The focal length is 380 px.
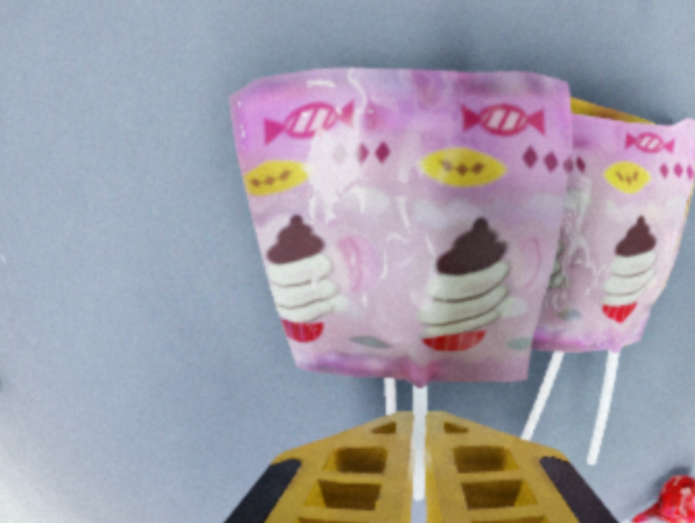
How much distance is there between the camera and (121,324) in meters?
0.123

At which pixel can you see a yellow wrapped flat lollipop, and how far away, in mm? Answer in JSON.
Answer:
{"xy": [554, 364], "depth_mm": 96}

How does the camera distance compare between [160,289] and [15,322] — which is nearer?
[160,289]

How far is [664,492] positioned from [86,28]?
0.961 feet

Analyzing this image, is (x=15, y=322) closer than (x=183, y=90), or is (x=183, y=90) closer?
(x=183, y=90)

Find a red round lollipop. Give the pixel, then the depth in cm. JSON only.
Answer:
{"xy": [677, 509], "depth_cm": 9.9}

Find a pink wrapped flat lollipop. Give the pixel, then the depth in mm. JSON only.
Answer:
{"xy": [397, 160], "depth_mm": 60}

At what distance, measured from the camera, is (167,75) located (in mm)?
90

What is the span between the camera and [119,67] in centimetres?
9.0

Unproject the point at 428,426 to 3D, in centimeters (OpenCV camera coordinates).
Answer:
(1.7, 3.5, 7.6)

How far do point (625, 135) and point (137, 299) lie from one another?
0.149 m

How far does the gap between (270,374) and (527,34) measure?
0.404 feet

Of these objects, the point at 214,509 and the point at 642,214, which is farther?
the point at 214,509

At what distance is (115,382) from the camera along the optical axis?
5.36 inches

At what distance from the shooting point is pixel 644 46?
6.8 cm

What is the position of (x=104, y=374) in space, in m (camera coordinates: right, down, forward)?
(-0.104, 0.044, 0.136)

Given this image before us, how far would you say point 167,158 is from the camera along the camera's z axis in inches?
3.87

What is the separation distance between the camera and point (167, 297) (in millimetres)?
115

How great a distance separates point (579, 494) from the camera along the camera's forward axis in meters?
0.043

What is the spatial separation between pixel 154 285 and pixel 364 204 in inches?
3.36
